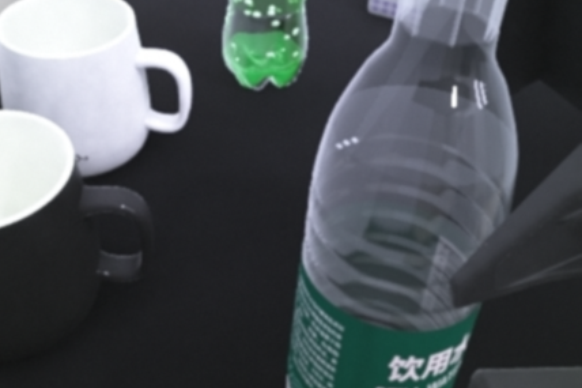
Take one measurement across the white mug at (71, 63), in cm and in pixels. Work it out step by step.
True size ≈ 11.6 cm
Edges: (12, 4), (145, 137)
Size in pixels = √((145 - 12)² + (137 - 4)²) = 188 px
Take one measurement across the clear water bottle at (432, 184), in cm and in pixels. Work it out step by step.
True size ≈ 5.3 cm
Edges: (314, 168), (512, 196)
Size in pixels = √((512 - 314)² + (196 - 168)²) = 200 px
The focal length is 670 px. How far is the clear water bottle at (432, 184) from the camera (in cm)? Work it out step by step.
Distance from the camera = focal length × true size / size in pixels = 670 × 5.3 / 200 = 17.8 cm
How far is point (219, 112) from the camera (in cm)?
49.0
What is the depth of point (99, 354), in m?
0.332
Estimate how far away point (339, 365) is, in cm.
21.0
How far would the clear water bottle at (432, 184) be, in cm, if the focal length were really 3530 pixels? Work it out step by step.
Distance from the camera = focal length × true size / size in pixels = 3530 × 5.3 / 200 = 93.5 cm
